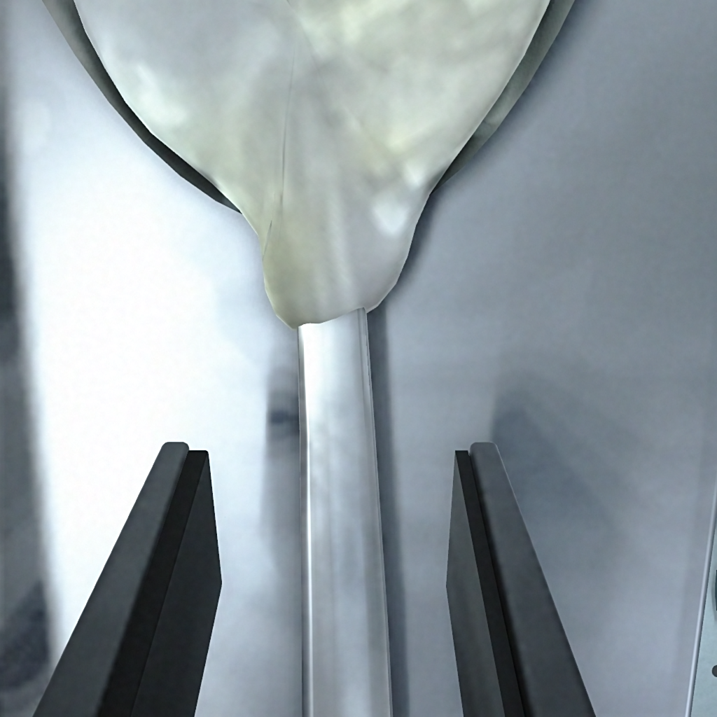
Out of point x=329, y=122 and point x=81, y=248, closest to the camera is point x=329, y=122.
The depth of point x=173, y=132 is 13.3cm.
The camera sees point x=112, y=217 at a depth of 16.1cm.
